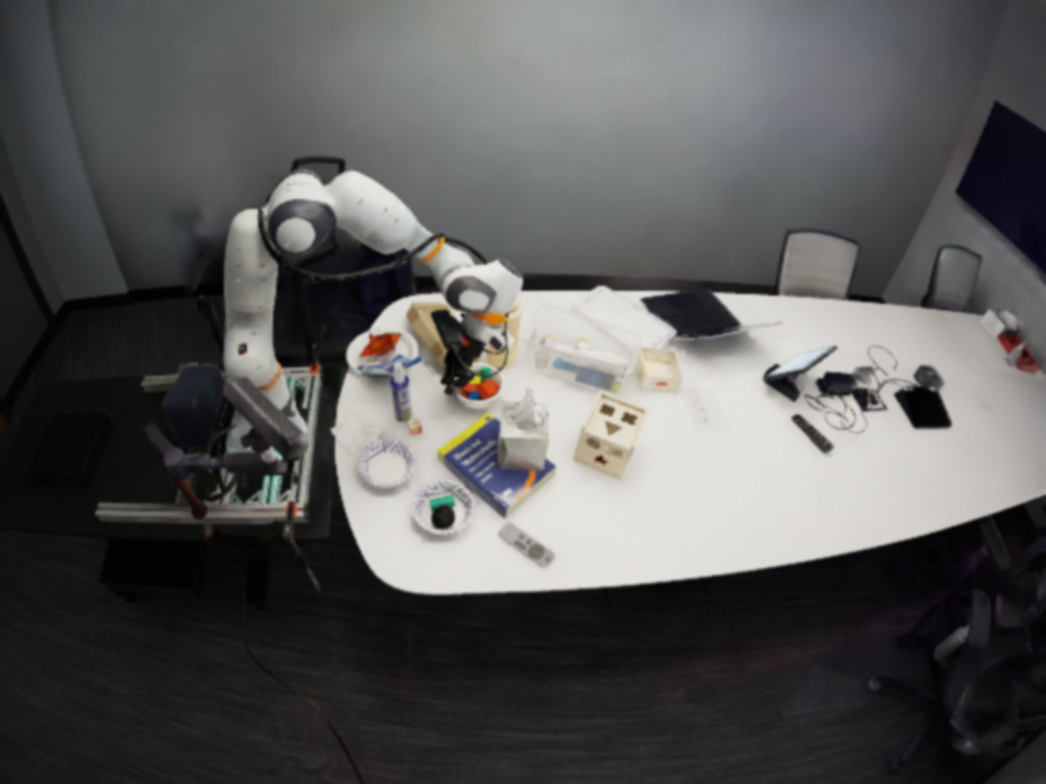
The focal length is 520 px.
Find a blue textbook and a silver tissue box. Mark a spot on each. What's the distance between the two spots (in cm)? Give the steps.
Blue textbook: pixel (482, 471), depth ≈ 126.7 cm
Silver tissue box: pixel (514, 443), depth ≈ 120.3 cm
Gap across the image ≈ 10.7 cm
Depth gap = 126.7 − 120.3 = 6.4 cm
Total distance = √(gap across the image² + depth gap²) = √(10.7² + 6.4²) = 12.5 cm
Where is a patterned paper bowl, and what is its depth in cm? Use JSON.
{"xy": [399, 461], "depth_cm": 131.2}
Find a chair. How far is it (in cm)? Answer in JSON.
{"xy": [973, 688], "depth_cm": 109.0}
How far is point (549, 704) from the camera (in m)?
1.589
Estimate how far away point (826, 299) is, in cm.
210.6
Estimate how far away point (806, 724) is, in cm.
153.2
